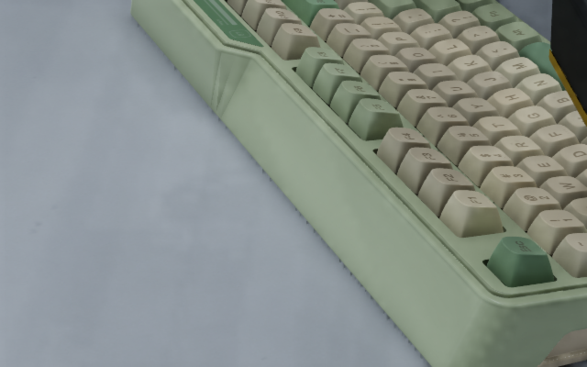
Query: does the spot at (x=209, y=351) sit closer to the lens than the spot at (x=228, y=179) does
Write 1 for yes and 0 for no.
Result: 1
Query: Which is nearer in depth, the spot at (x=187, y=30) or the spot at (x=49, y=340)?
Result: From the camera's viewpoint, the closer of the spot at (x=187, y=30) and the spot at (x=49, y=340) is the spot at (x=49, y=340).
Query: From where this photo was taken, how far away is the spot at (x=437, y=101)? In cm, please.
Result: From the viewpoint of this photo, the spot at (x=437, y=101) is 78.2 cm away.
